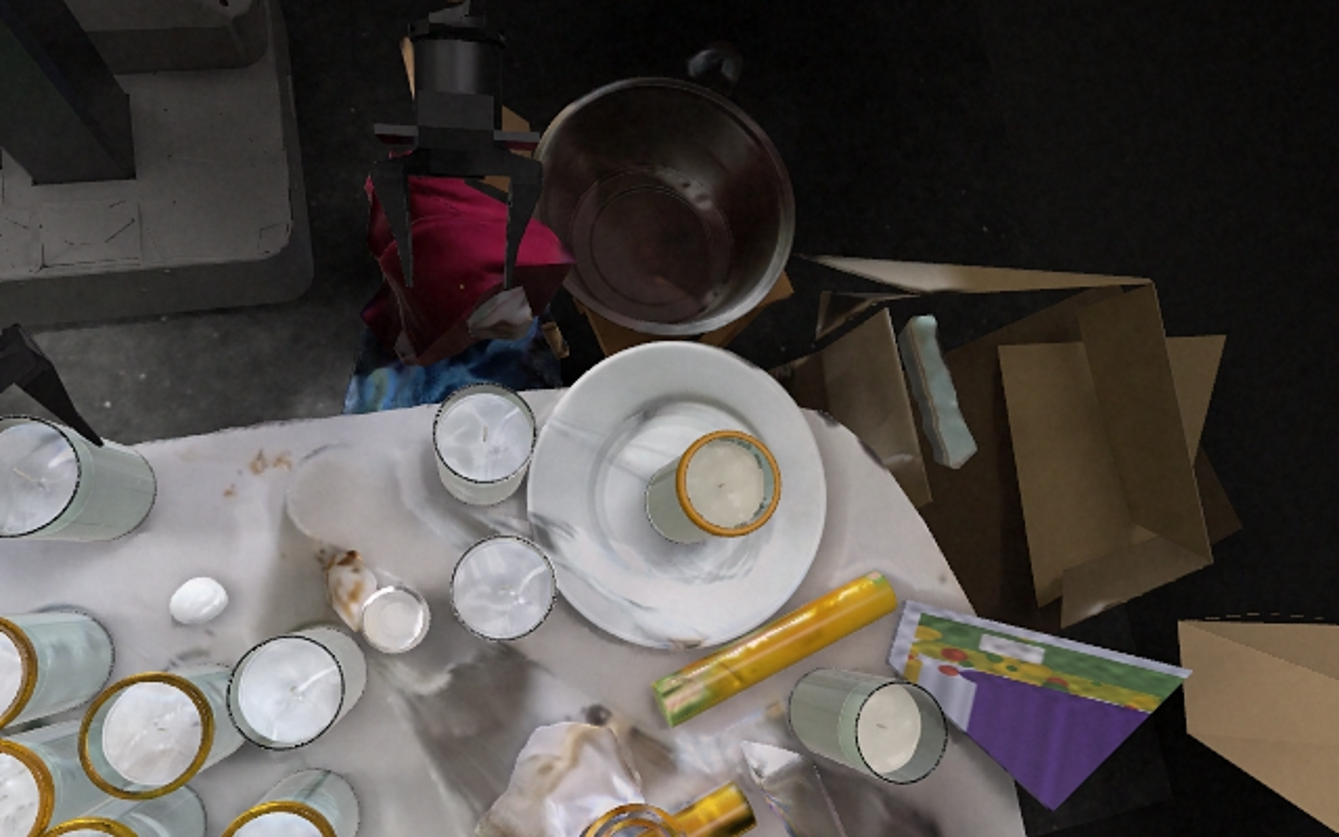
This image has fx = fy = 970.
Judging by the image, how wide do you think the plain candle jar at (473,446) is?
roughly 70 mm
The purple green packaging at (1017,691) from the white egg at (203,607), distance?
roughly 645 mm
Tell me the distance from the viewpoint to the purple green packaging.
roughly 812 mm
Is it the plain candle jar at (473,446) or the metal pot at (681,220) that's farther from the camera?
the metal pot
